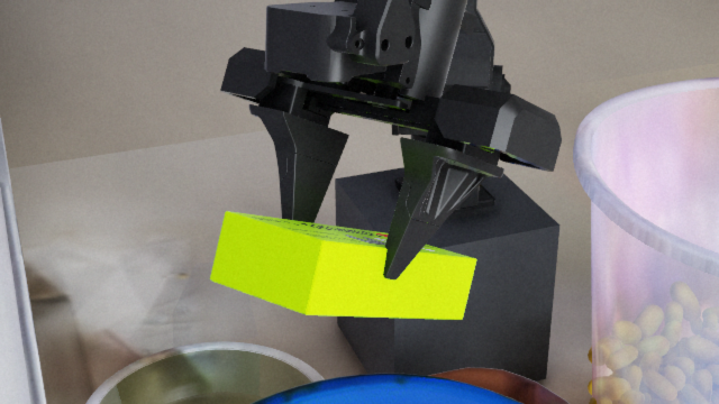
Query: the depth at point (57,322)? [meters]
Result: 1.04 meters
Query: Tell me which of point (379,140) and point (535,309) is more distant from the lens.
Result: point (379,140)
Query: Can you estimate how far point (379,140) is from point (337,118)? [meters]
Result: 0.09 meters
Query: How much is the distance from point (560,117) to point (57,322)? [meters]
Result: 0.72 meters
